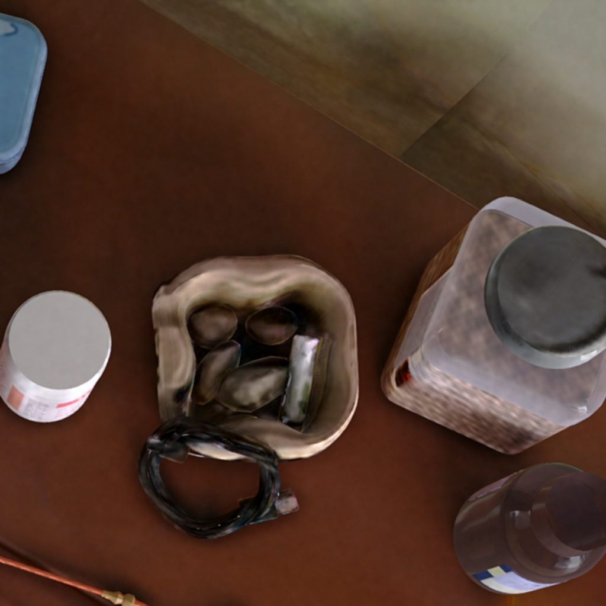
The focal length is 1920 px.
In camera coordinates, the black coiled cable located at (177,517) has a depth of 104.6 centimetres.
In camera coordinates, the thin red rod located at (127,602) has a depth of 103.3 centimetres.
In camera coordinates, the clear bottle located at (525,519) has a depth of 98.9 centimetres.
In camera coordinates, the large pebble located at (244,379) has a depth of 104.0 centimetres.
In camera coordinates, the point at (226,22) has a depth of 117.8 centimetres.
